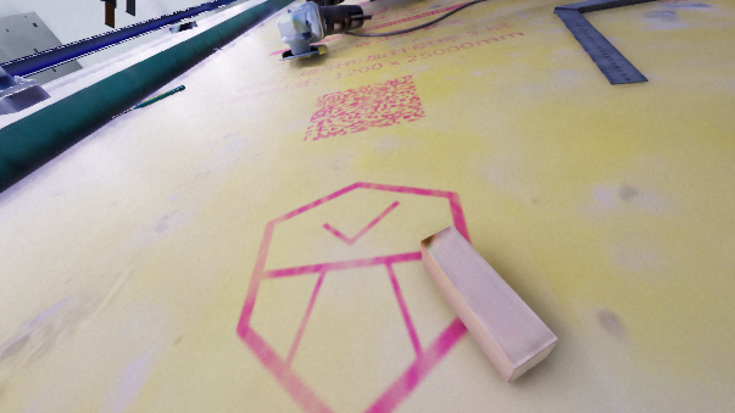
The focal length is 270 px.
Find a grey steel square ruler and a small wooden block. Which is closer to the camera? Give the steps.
Grey steel square ruler: at (585, 34), depth ≈ 34.8 cm
Small wooden block: at (454, 261), depth ≈ 13.0 cm
Compare the depths: 13.0 < 34.8
Closer to the camera: small wooden block
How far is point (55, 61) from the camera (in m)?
0.630
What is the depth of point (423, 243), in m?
0.140
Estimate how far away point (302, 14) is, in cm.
52.9
